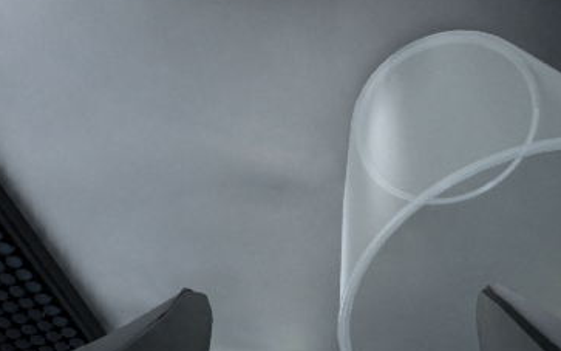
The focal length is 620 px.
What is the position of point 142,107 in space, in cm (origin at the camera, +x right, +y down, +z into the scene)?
(-4.3, -2.1, 20.8)

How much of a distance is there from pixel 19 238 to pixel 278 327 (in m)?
0.104

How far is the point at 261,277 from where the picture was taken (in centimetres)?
24.6

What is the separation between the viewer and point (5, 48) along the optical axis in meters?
0.199

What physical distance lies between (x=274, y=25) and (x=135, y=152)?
0.211 ft

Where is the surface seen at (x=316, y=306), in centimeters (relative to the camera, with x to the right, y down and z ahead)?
(1.5, 5.5, 25.5)

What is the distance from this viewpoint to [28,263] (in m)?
0.235

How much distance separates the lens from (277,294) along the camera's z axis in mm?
251

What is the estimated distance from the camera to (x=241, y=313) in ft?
0.841

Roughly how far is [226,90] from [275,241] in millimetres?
63

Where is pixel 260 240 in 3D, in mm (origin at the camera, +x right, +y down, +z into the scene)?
(-7, 25, 237)

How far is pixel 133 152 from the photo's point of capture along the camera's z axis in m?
0.217

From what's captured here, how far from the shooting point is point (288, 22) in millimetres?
193

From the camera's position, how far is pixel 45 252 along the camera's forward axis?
0.774 feet

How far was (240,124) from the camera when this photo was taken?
0.693 feet
